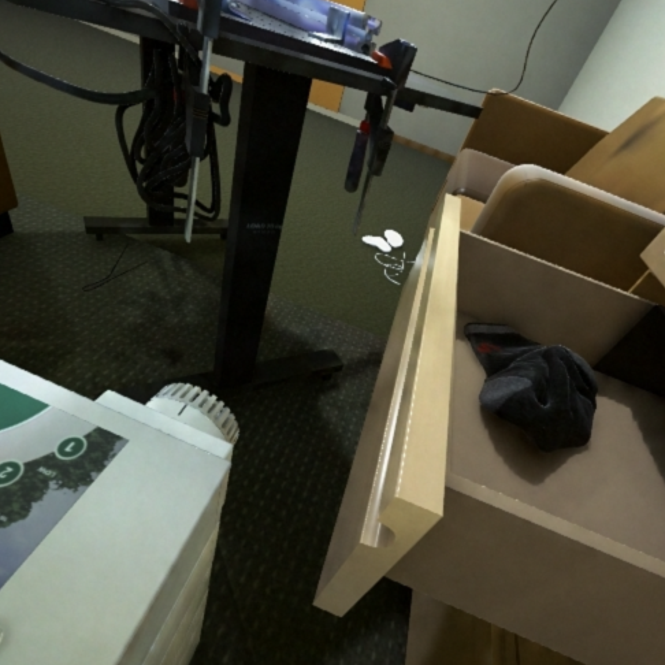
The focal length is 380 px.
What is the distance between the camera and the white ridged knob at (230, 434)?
I'd estimate 9.5 in.
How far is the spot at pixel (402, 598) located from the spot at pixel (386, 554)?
About 27.1 in, straight-line.
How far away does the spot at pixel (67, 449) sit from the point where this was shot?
7.0 in from the camera.
